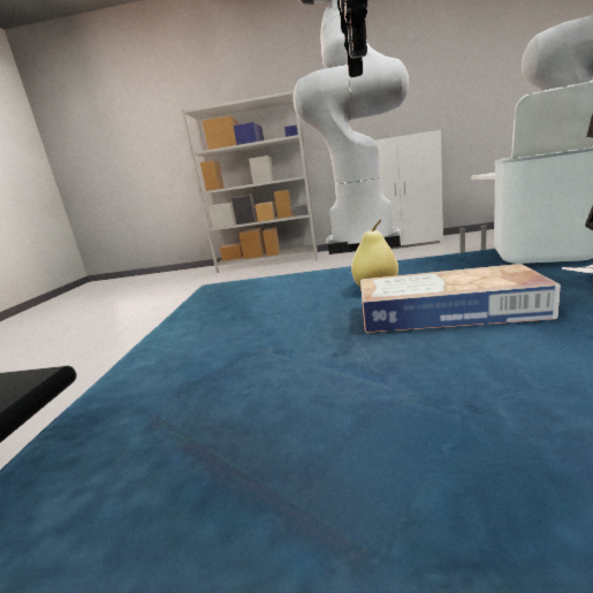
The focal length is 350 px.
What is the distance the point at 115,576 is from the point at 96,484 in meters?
0.078

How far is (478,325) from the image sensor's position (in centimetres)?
37.9

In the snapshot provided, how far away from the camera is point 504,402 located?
0.258 m

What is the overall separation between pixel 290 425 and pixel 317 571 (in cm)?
10.8

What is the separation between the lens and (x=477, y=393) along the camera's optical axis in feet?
0.894

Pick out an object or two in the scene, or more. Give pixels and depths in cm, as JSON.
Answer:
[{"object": "yellow pear", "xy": [370, 265], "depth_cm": 50.4}]

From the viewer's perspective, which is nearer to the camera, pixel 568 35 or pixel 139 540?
pixel 139 540

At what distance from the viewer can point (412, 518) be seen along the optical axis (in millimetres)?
185

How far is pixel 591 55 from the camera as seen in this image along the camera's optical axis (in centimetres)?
66.2

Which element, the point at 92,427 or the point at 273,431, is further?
the point at 92,427

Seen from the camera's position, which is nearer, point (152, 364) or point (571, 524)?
point (571, 524)

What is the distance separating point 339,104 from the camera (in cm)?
74.3

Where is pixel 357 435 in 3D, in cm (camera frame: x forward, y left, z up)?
(24.8, -4.4, -9.9)

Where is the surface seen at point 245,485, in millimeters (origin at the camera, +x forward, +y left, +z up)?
(222, 32, -119)

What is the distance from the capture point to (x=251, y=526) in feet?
0.638

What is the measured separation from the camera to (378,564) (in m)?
0.166

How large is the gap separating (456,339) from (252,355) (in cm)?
21.8

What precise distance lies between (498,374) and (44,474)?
14.23 inches
